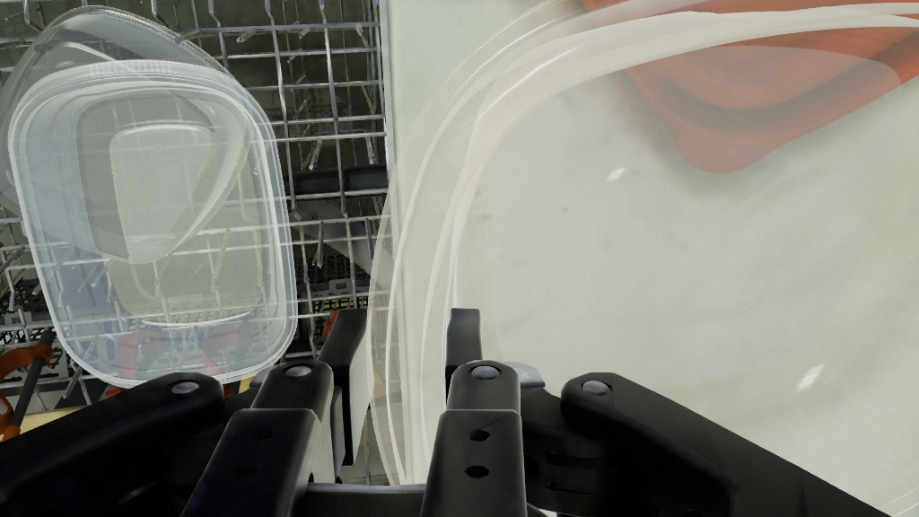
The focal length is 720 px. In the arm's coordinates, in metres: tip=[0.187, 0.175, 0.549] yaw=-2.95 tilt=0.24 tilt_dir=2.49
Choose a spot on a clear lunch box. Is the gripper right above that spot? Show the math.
Clear lunch box: at (179, 182)
Where the gripper would land: (354, 48)
Offset right in the picture ≈ -0.129 m
Offset up in the picture ≈ -0.070 m
Picture right, in the arm's axes = (cos(yaw), sin(yaw)) = (cos(-2.95), sin(-2.95)) = (-0.982, -0.190)
Picture up, in the arm's axes = (-sin(yaw), cos(yaw)) = (0.190, -0.982)
Move = offset right × picture right + offset up × picture up = -0.129 × (-0.982, -0.190) + (-0.070) × (0.190, -0.982) = (0.113, 0.093) m
New position = tip + move = (0.187, 0.175) + (0.113, 0.093) = (0.300, 0.268) m
Length of the move = √(0.113² + 0.093²) = 0.146 m
Lined up (within 0.02 m)? 0.146 ≥ 0.02, so no
